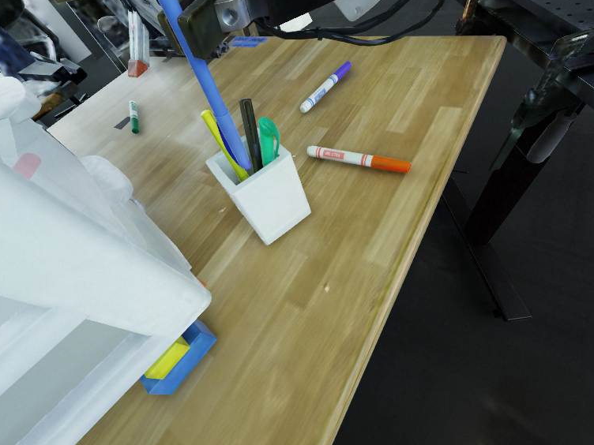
Input: Report the depth value at pixel column 400, row 433. (in centimeters) Format: JSON
Output: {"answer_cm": 75.6}
Input: What is the Euclidean distance between pixel column 419, row 49 and pixel column 519, row 385 (centimeters)? Format: JSON
Output: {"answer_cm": 92.8}
Input: What's the length of the vector from pixel column 555, row 216 to the blue pen at column 208, row 86 (centimeters)? Format: JSON
Output: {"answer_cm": 131.2}
Input: Checking: how far is pixel column 419, row 49 from my camera right now (centimeters)? Format: JSON
Output: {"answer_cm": 46.1}
Input: What depth does the camera see the blue pen at column 208, row 86 at (centimeters)? Format: JSON
Output: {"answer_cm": 17.4}
Input: Depth to the small blue box at column 175, row 357, please. (in centimeters) Format: JSON
Output: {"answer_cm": 22.3}
Input: How far away does pixel column 524, row 87 sit from the point where this was shot (centimeters)? Format: JSON
Output: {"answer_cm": 138.4}
Input: Pixel column 95, row 314 and pixel column 555, row 216: which is further from the camera? Format: JSON
Output: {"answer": "pixel column 555, row 216"}
